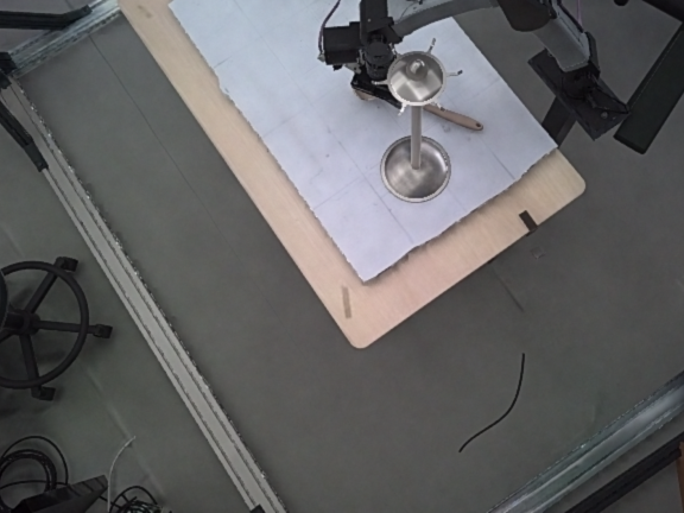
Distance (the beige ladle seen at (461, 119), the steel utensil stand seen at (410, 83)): 0.4m
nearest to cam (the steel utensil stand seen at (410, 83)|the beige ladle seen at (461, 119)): The steel utensil stand
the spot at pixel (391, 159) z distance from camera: 1.3m
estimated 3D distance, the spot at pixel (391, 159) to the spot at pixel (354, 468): 1.0m
